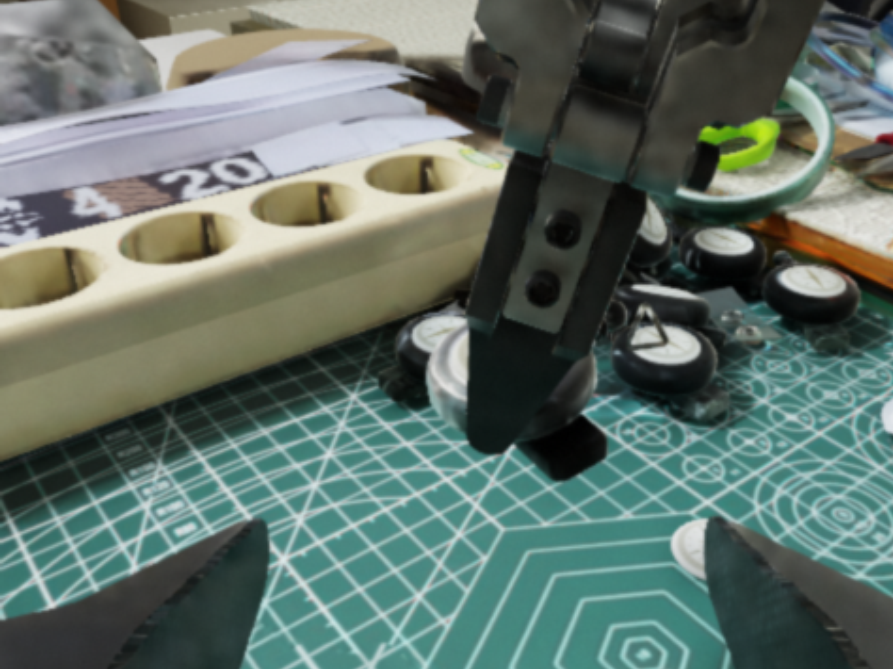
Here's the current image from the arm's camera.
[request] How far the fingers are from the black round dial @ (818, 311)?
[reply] 245mm
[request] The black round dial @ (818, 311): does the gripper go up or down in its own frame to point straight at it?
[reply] Down
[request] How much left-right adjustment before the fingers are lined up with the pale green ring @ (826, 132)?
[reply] Right: 139mm
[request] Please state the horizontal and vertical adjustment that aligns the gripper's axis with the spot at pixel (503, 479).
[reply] Right: 6mm; down: 53mm
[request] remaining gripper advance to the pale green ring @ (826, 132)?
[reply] 292mm
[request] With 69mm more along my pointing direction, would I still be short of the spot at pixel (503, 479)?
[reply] Yes
